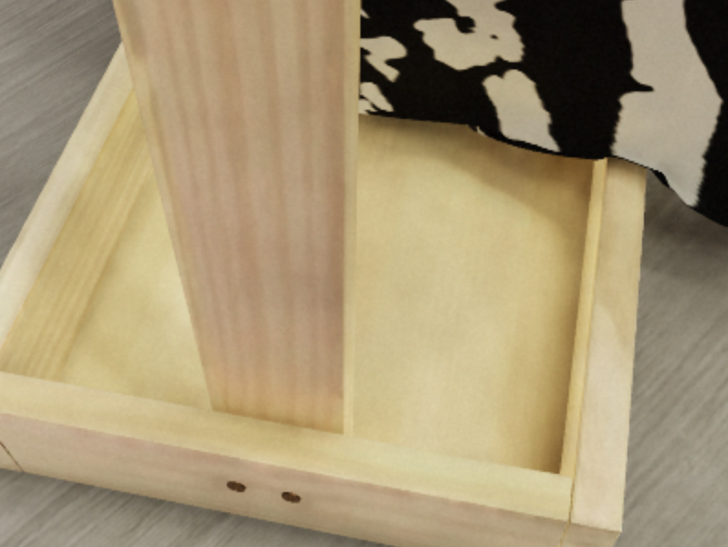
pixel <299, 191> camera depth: 219 millimetres
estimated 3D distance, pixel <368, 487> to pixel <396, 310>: 113 millimetres
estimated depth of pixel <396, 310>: 399 millimetres
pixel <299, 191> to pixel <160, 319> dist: 198 millimetres
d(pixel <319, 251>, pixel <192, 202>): 33 millimetres
